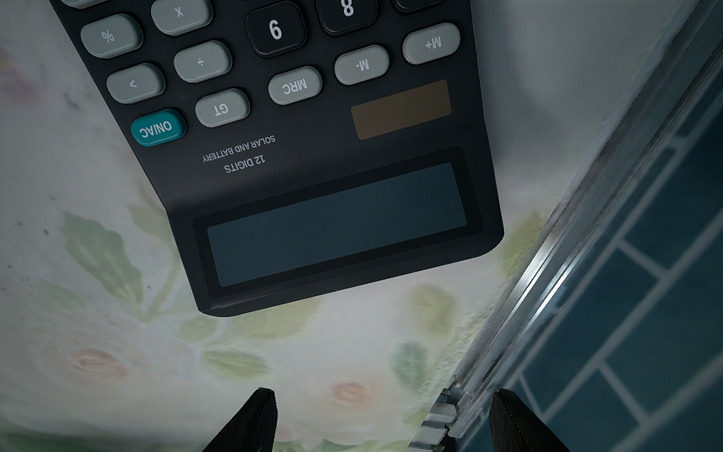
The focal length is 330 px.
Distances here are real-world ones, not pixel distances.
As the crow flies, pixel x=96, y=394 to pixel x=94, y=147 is 16.2 cm.
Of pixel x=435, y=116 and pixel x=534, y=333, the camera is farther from pixel x=534, y=333.
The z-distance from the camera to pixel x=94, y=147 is 13.3 cm.
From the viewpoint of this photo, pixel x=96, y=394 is 20.4 cm away.
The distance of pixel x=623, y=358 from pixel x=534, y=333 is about 6.3 cm.
